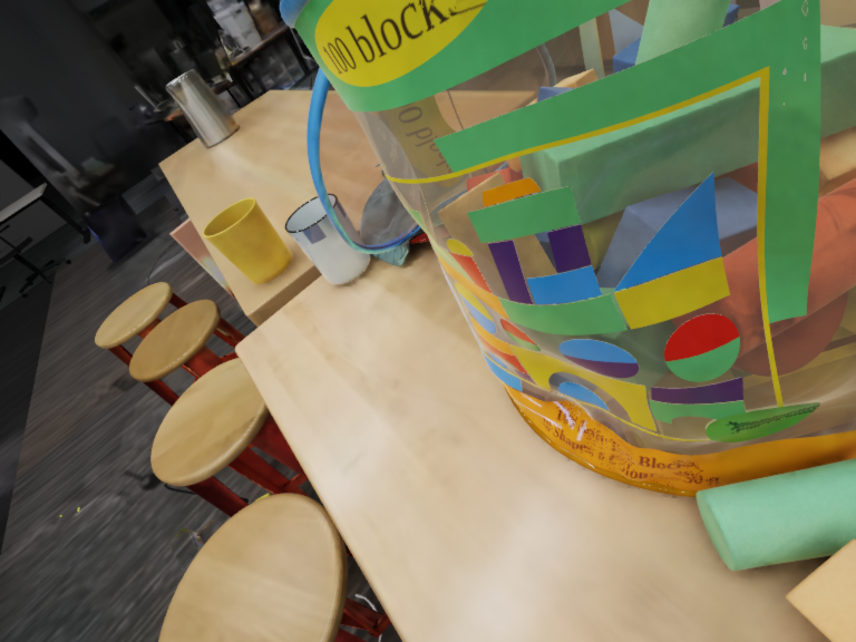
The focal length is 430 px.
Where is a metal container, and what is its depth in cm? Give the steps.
Pixel: (206, 115)
Endpoints: (186, 119), (218, 97)
Size in the image = sqrt((218 - 186)^2 + (119 - 97)^2) = 39 px
True size ≈ 13.9 cm
Distance from the camera = focal length * true size / size in the image = 430 * 13.9 / 39 = 153.3 cm
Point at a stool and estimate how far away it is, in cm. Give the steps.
Pixel: (148, 304)
Endpoints: (109, 350), (170, 286)
Size in the image = sqrt((170 - 109)^2 + (350 - 286)^2) = 88 px
True size ≈ 33.4 cm
Distance from the camera = focal length * true size / size in the image = 430 * 33.4 / 88 = 163.2 cm
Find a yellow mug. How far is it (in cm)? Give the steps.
Pixel: (245, 230)
Endpoints: (224, 209), (271, 279)
Size in the image = sqrt((271 - 224)^2 + (279 - 209)^2) = 84 px
True size ≈ 12.8 cm
Distance from the camera = focal length * true size / size in the image = 430 * 12.8 / 84 = 65.5 cm
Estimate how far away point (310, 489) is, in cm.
164.3
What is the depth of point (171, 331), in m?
1.443
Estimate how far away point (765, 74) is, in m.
0.102
